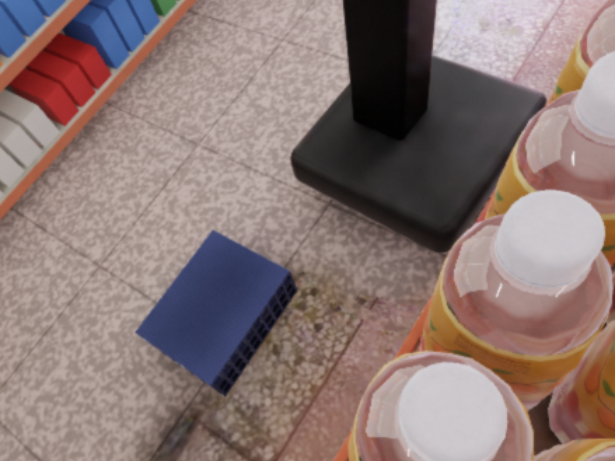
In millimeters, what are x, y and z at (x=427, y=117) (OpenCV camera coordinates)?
(353, -336, 1624)

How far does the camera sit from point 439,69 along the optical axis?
5.614 ft

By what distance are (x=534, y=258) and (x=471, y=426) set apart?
0.065 meters

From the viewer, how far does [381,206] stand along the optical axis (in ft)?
4.956

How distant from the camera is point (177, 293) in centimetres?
153.2

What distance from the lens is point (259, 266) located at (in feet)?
5.049

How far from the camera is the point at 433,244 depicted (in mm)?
1482

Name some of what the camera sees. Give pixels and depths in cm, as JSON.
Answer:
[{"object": "large yellow label bottle", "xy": [507, 307], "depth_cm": 21.7}]

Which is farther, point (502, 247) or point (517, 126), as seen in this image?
point (517, 126)

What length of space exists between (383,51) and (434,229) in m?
0.478

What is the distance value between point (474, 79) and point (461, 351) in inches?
61.75

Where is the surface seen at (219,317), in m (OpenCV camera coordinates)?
(-0.261, 0.254, 1.475)

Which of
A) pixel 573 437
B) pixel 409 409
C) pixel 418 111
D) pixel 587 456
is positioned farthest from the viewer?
pixel 418 111

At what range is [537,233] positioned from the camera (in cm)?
19.7

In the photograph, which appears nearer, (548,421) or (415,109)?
(548,421)

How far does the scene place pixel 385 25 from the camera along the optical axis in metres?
1.275

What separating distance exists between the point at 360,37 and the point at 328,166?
0.379m

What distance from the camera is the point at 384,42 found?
4.330 ft
